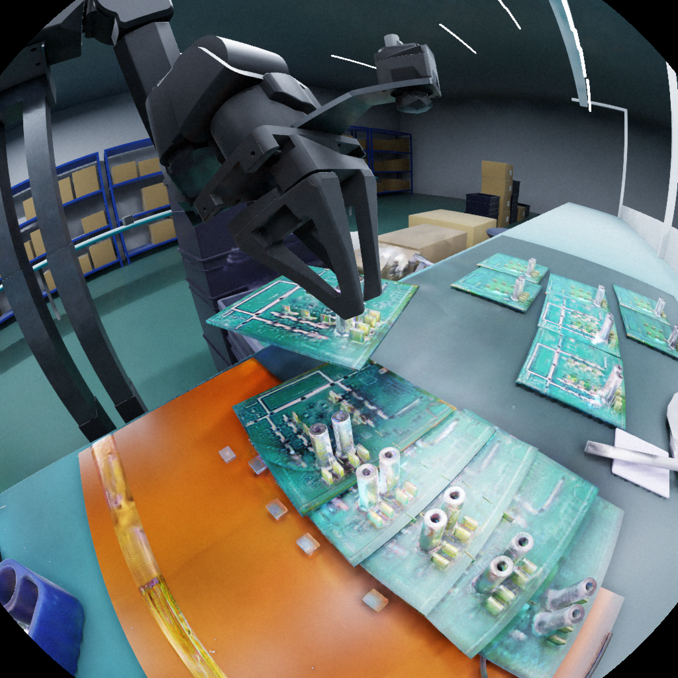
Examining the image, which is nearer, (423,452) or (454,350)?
(423,452)

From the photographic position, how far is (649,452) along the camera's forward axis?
0.138 metres

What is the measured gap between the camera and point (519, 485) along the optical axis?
137 mm

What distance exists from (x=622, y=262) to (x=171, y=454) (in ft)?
3.688

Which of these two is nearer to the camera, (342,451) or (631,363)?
(342,451)

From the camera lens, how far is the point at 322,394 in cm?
23.2

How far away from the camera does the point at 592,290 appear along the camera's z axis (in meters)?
0.396

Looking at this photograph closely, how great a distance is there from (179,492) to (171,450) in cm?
4.1

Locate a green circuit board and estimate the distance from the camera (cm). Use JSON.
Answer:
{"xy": [357, 539], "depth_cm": 12.6}

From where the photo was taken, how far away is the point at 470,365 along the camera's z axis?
26.9 centimetres

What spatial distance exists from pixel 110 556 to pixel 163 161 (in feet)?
0.924

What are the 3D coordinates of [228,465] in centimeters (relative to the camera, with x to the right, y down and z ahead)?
(-7.7, 8.9, 18.5)

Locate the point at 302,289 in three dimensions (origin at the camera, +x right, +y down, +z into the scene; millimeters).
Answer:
(-30, -41, 241)

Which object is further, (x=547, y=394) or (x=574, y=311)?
(x=574, y=311)

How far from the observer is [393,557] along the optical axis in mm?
117

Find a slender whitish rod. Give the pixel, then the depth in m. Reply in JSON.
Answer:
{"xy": [644, 459], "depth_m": 0.126}

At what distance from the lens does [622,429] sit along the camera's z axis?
0.545 ft

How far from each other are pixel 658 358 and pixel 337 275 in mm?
448

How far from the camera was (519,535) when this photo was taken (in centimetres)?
9.2
